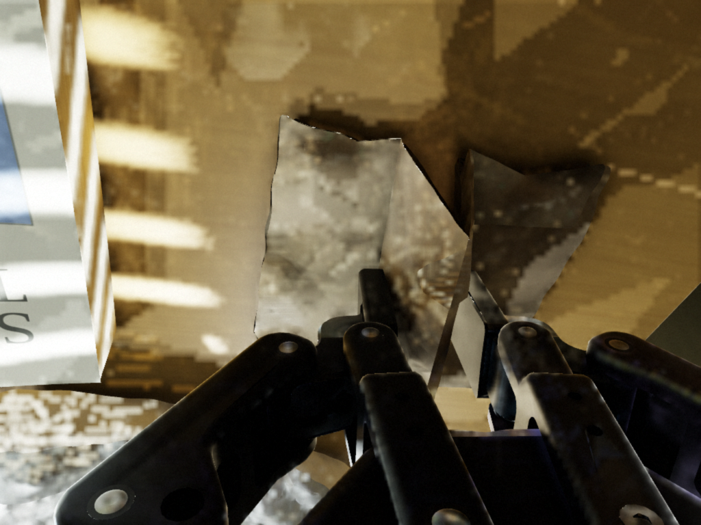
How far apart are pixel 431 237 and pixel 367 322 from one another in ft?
0.08

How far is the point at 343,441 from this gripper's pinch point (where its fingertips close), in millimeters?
127

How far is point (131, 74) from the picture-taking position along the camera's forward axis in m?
0.13

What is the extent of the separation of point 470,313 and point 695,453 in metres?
0.06

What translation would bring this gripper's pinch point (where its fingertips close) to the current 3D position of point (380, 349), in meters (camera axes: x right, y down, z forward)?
(-0.014, 0.008, -0.054)

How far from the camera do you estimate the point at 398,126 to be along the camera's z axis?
5.66 inches

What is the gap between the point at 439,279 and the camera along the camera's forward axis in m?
0.12

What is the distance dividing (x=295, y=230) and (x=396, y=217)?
0.106 ft

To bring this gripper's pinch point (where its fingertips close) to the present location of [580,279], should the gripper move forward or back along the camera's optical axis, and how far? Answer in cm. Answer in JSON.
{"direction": "forward", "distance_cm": 1.9}

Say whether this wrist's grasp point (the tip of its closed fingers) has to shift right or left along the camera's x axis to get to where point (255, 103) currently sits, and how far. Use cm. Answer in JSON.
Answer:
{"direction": "left", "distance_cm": 4.4}

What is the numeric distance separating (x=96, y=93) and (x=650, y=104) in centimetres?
14.0

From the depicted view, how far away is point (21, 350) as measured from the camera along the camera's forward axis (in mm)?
165

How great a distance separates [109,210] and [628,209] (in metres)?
0.15

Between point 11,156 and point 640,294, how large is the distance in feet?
0.65

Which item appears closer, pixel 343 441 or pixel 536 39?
pixel 536 39

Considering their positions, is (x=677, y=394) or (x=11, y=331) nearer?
(x=677, y=394)

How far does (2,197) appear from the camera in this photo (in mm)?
126

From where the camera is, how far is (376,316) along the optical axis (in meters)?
0.14

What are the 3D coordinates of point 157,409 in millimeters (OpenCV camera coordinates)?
(-78, 60, 223)

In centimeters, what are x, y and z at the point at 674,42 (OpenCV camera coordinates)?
(7.7, -5.2, 13.0)

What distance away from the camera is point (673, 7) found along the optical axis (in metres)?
0.12

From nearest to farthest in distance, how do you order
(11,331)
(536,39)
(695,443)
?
1. (695,443)
2. (536,39)
3. (11,331)

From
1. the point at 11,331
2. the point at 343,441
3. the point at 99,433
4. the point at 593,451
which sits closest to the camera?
the point at 593,451

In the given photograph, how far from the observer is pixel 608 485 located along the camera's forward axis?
7.7 centimetres

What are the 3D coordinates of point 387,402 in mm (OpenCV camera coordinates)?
(6, 24, 93)

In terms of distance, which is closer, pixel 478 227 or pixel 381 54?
pixel 381 54

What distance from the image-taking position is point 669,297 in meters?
0.20
